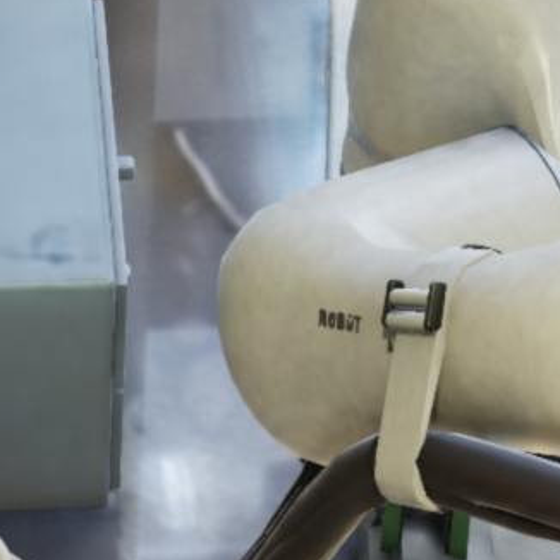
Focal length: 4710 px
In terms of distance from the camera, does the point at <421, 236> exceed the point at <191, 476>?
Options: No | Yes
No
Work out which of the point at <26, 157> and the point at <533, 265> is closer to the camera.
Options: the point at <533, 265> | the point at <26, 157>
the point at <533, 265>
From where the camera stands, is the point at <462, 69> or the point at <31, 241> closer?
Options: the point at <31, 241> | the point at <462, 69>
the point at <462, 69>
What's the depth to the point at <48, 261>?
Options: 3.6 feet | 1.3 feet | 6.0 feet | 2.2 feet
6.0 feet
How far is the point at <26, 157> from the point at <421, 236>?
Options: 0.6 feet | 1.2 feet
1.2 feet
